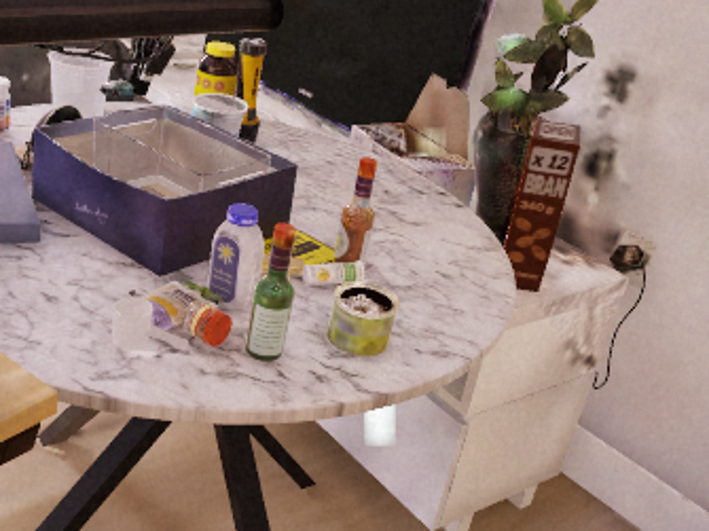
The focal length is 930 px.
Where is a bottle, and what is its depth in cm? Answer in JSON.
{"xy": [235, 293], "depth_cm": 123.2}
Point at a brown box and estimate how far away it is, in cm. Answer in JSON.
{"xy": [530, 244], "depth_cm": 170.7}
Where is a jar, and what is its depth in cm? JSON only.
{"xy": [200, 312], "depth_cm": 114.7}
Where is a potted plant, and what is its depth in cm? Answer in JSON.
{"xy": [517, 111], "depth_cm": 174.7}
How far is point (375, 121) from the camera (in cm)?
220.0
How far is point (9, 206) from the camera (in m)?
1.347
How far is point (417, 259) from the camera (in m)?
1.479
